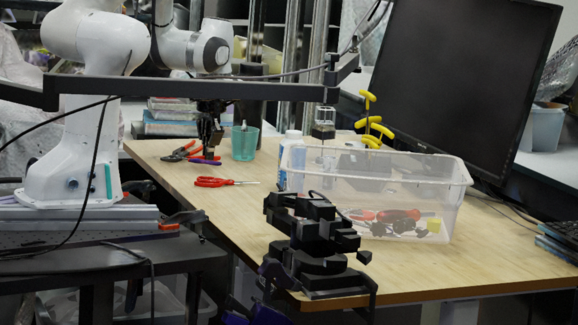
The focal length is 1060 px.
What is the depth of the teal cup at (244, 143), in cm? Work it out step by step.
True span ≈ 8.0 cm
Opposite edges: (244, 132), (244, 161)
Span in pixels = 161 - 132 = 29 px
Depth = focal length · true span / span in pixels = 1060 · 8.0 / 29 = 292.4 cm
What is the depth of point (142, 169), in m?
4.423
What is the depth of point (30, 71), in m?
3.400
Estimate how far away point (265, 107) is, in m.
4.576
